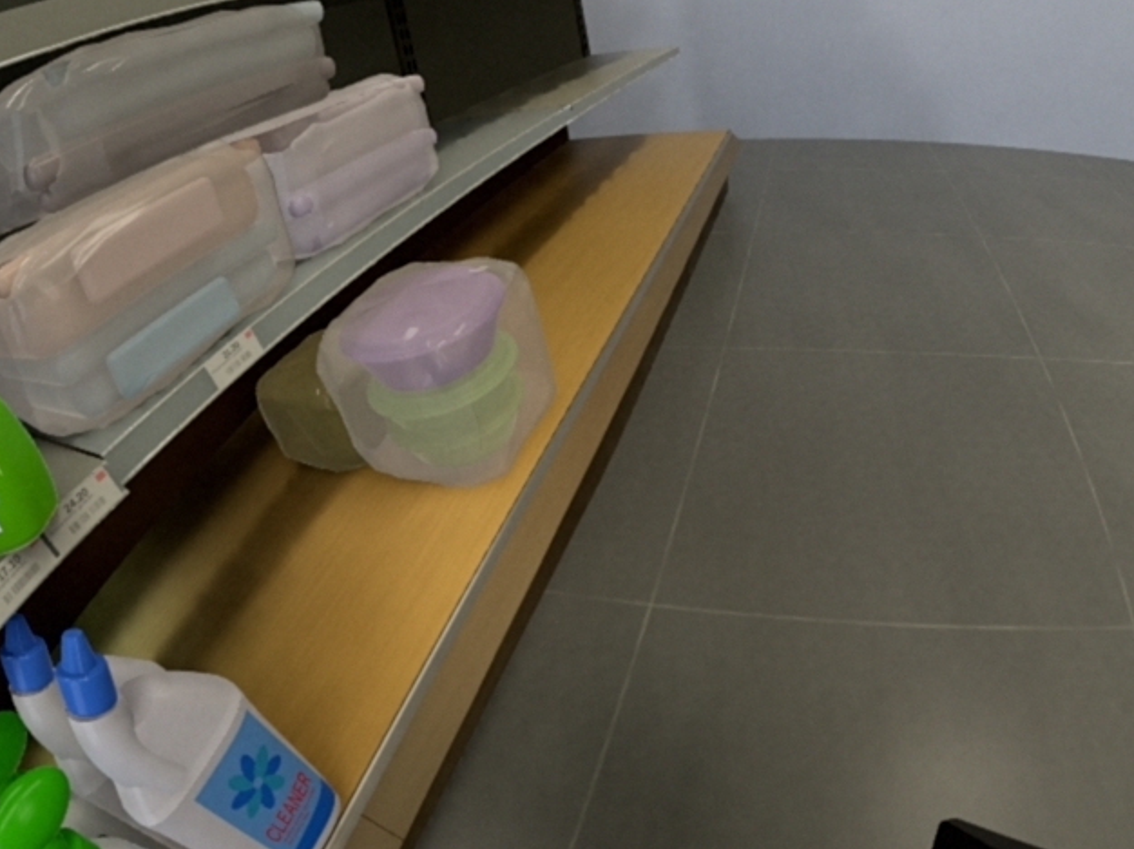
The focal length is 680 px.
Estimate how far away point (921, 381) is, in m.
1.060
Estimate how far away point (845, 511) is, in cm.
85.6
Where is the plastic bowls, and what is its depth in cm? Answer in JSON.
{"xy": [406, 362], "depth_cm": 61.9}
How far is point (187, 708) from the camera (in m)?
0.318
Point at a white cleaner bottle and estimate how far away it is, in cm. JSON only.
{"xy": [223, 786], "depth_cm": 32.9}
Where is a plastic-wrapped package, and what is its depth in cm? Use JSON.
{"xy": [196, 75], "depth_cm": 38.6}
